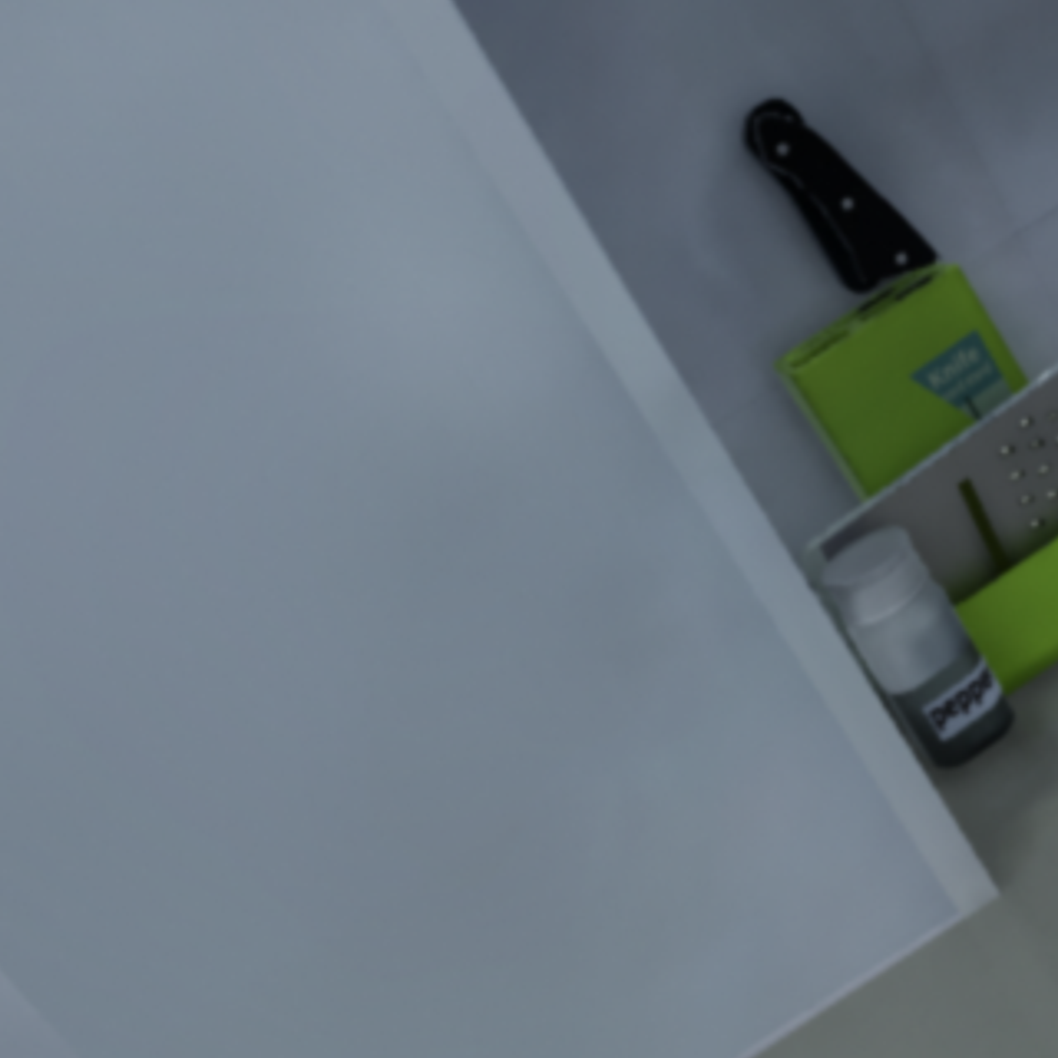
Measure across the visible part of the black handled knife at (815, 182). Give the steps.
Actual size ~ 11.7 cm
Opposite edges: (755, 122), (905, 272)
Size in the image = sqrt((905 - 755)**2 + (272 - 122)**2) = 212 px
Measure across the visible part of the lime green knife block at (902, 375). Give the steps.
Actual size ~ 11.8 cm
Opposite edges: (817, 433), (990, 317)
Size in the image = sqrt((990 - 817)**2 + (433 - 317)**2) = 208 px
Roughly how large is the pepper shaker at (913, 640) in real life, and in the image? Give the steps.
Actual size ~ 13.0 cm
Opposite edges: (853, 540), (980, 753)
Size in the image = sqrt((980 - 853)**2 + (753 - 540)**2) = 248 px
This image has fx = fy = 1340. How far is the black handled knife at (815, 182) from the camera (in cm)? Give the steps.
Distance from the camera = focal length * actual size / size in the image = 1340 * 11.7 / 212 = 74.0 cm
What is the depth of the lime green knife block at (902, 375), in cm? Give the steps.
Distance from the camera = focal length * actual size / size in the image = 1340 * 11.8 / 208 = 76.0 cm
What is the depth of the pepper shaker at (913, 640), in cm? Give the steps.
Distance from the camera = focal length * actual size / size in the image = 1340 * 13.0 / 248 = 70.2 cm
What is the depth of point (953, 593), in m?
0.770
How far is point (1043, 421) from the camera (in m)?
0.749
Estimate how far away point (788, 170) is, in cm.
72.0
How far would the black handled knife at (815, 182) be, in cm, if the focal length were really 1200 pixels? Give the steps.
Distance from the camera = focal length * actual size / size in the image = 1200 * 11.7 / 212 = 66.2 cm
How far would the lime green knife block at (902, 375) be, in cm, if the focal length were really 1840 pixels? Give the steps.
Distance from the camera = focal length * actual size / size in the image = 1840 * 11.8 / 208 = 104.4 cm
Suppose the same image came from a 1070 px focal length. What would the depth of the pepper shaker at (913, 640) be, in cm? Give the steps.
Distance from the camera = focal length * actual size / size in the image = 1070 * 13.0 / 248 = 56.1 cm
